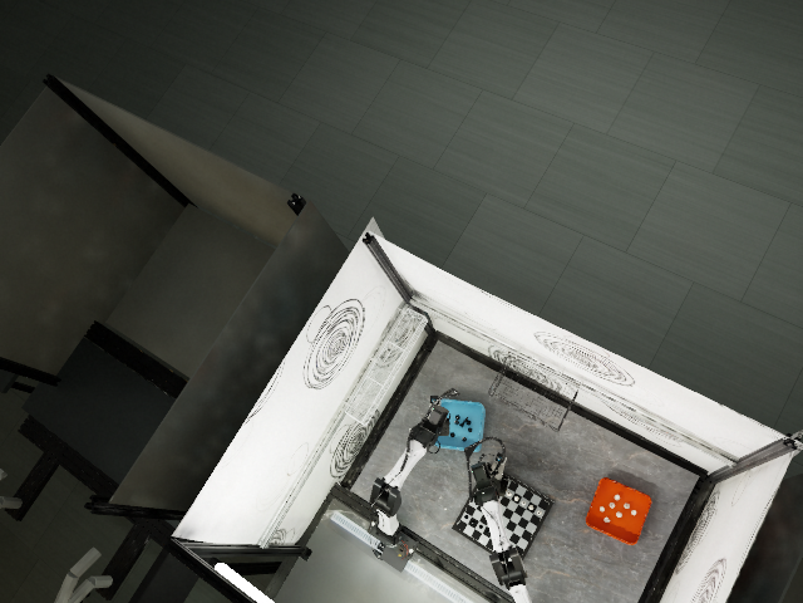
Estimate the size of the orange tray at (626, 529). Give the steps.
Real span ≈ 18.6 cm
Edges: (608, 535), (628, 487)
Span in the image = sqrt((628 - 608)^2 + (535 - 487)^2) = 52 px
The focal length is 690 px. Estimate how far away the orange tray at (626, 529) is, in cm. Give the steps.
Depth = focal length * real span / span in the image = 690 * 18.6 / 52 = 246.8 cm
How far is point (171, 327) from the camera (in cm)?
319.8
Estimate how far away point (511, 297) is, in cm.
366.4
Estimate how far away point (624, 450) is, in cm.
256.3
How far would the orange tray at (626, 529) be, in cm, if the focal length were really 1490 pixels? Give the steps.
Depth = focal length * real span / span in the image = 1490 * 18.6 / 52 = 533.0 cm
